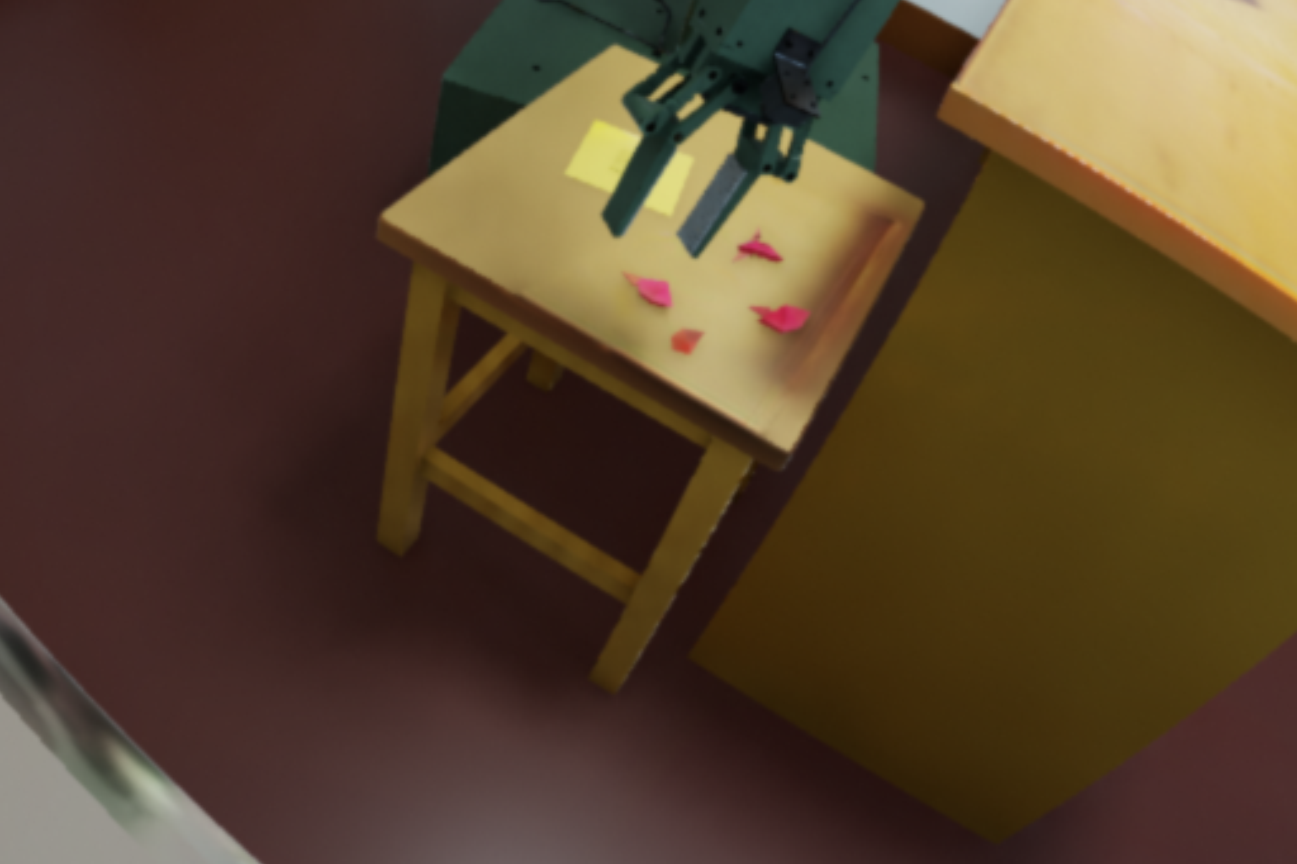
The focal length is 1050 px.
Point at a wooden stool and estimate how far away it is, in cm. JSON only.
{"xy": [854, 229], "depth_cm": 93.8}
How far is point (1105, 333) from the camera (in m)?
0.66
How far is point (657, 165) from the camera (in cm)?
60.2
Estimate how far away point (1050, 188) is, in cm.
62.9
